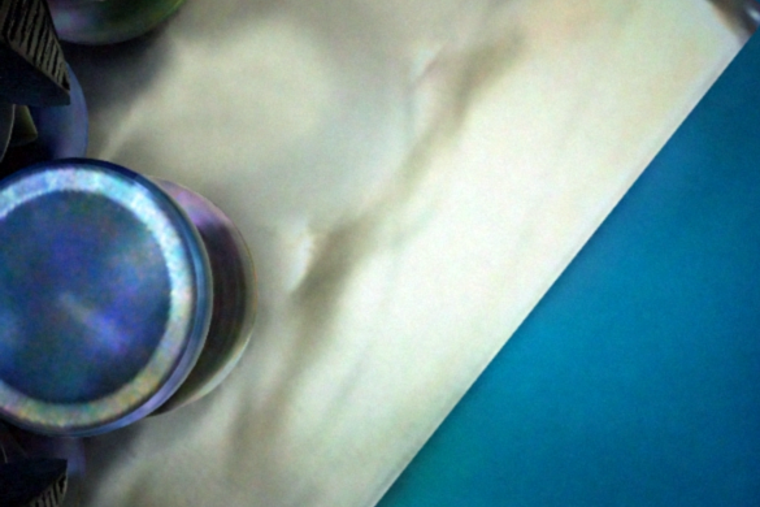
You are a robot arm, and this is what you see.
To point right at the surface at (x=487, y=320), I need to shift 9.1 cm right and 1.0 cm down.
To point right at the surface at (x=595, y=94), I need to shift 11.9 cm right and 4.8 cm up.
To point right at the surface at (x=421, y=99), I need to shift 7.4 cm right and 4.7 cm up.
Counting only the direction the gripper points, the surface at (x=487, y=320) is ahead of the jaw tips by 4.4 cm.
